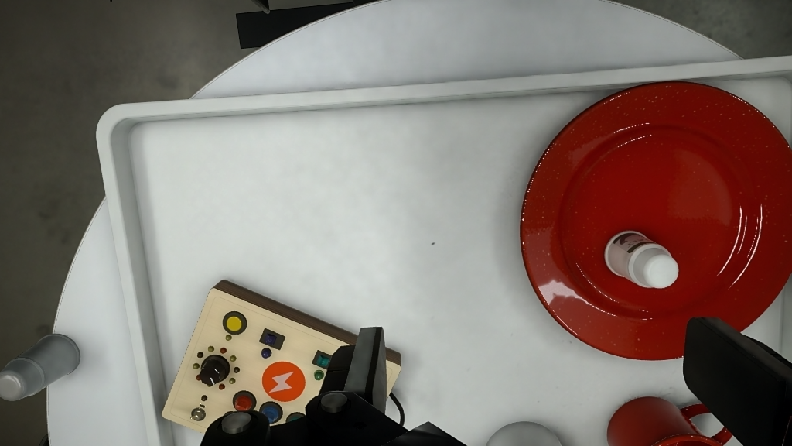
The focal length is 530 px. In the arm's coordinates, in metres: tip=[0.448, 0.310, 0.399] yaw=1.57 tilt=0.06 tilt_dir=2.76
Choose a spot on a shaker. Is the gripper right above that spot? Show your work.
Shaker: pixel (657, 272)
Where the gripper would land: (441, 196)
Gap right in the picture: about 0.172 m
Gap up in the picture: about -0.062 m
Picture right, in the arm's axes = (cos(yaw), sin(yaw)) = (cos(1.57), sin(1.57)) = (0.001, 1.000)
Picture up, in the arm's axes = (-sin(yaw), cos(yaw)) = (-1.000, 0.001)
Move = gap right * picture right + gap up * picture up = 0.172 * (0.001, 1.000) + (-0.062) * (-1.000, 0.001) = (0.062, 0.172) m
New position = tip + move = (0.448, 0.310) + (0.062, 0.172) = (0.510, 0.482) m
Length of the move = sqrt(0.062^2 + 0.172^2) = 0.183 m
Lined up (within 0.02 m)? 0.183 >= 0.02, so no
